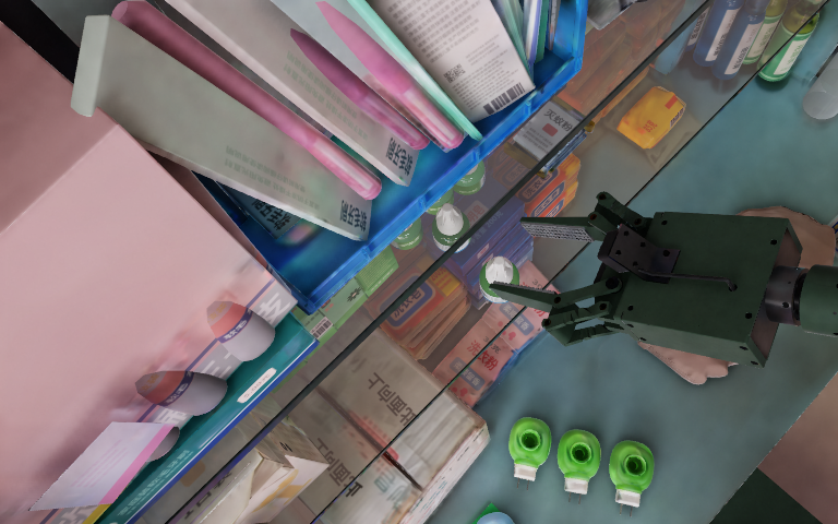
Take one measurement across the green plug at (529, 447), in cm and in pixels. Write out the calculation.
Actual span ~ 7.9 cm
Edges: (529, 417), (529, 480)
Span in pixels = 480 - 417 = 63 px
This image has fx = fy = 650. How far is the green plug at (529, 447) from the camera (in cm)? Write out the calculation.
Depth = focal length * actual span / span in pixels = 650 * 7.9 / 63 = 81.5 cm
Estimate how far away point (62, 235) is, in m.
0.20
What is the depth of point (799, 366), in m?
0.88
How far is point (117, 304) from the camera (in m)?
0.23
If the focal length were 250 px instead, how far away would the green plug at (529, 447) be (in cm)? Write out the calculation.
Depth = focal length * actual span / span in pixels = 250 * 7.9 / 63 = 31.3 cm
